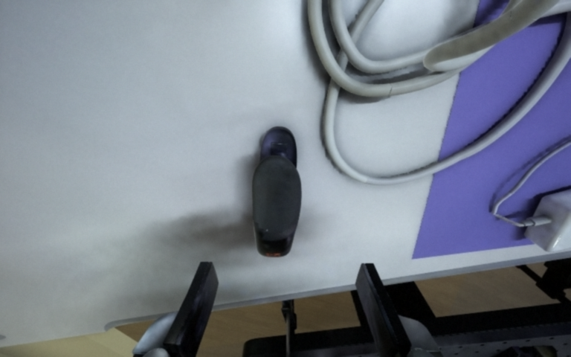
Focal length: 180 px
How far to the side of the end effector does the surface at (x=337, y=115) lie?
A) left 5 cm
B) right 5 cm
B
What lateral offset do the fingertips have to make up to be aligned with the small usb plug at (x=537, y=221)?
A) left 28 cm
B) right 28 cm
B
Is the black gadget at (x=271, y=195) leftward or rightward of the gripper?
A) left
B) right
A
How far do the fingertips need to slide left or right to match up with the thin white cable at (x=515, y=188)?
A) right 24 cm
B) left 24 cm
A
